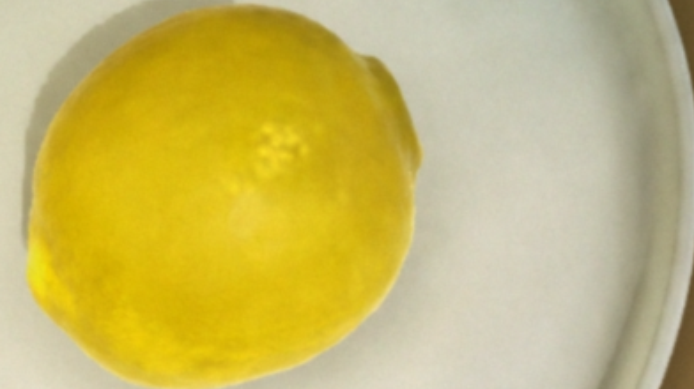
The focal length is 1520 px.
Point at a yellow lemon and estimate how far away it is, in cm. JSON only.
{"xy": [236, 163], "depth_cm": 25.3}
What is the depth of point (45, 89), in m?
0.356
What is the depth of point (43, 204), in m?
0.273
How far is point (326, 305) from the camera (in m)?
0.264
